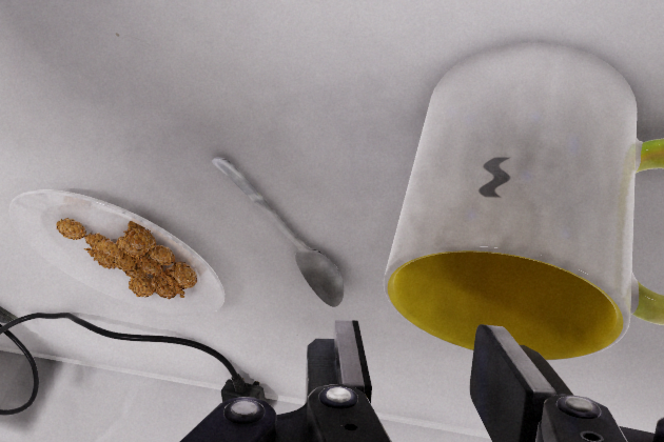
Q1. Hey, is the silver spoon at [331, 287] within 10 cm of your fingertips right now? Yes or no?
A1. no

Q2. Which direction along each gripper axis, and how far, to get the fingertips on the white mug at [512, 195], in cm?
A2. 3.7 right, 3.6 up, 4.3 forward

Q3. Euclidean distance, fingertips → point [22, 233], in cm?
A3. 43.9

Q4. How far laterally do the gripper fingers have to travel to be aligned with point [137, 205], in cm?
A4. 15.3 left

Q5. In the wrist image, what vertical offset does point [640, 213] have from the end effector's pointing axis, in cm?
A5. 0.8 up

Q6. What's the forward offset of point [640, 213] from the fingertips along the tool axis, in cm?
A6. 13.9

Q7. Along the gripper's pointing direction, how far is the fingertip plane from point [137, 205], in cm?
A7. 28.4

